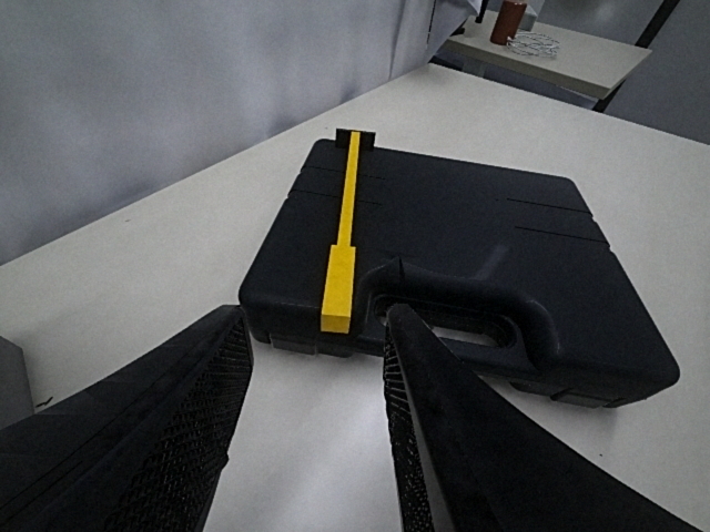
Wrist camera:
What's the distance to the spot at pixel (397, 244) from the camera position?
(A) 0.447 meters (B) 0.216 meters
B
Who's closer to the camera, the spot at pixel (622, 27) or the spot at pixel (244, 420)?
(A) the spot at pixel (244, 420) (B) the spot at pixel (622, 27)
A
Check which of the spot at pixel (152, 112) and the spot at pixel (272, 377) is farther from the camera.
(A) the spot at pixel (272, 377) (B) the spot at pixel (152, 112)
B
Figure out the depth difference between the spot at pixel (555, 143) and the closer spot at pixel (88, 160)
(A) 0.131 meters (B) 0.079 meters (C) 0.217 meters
C
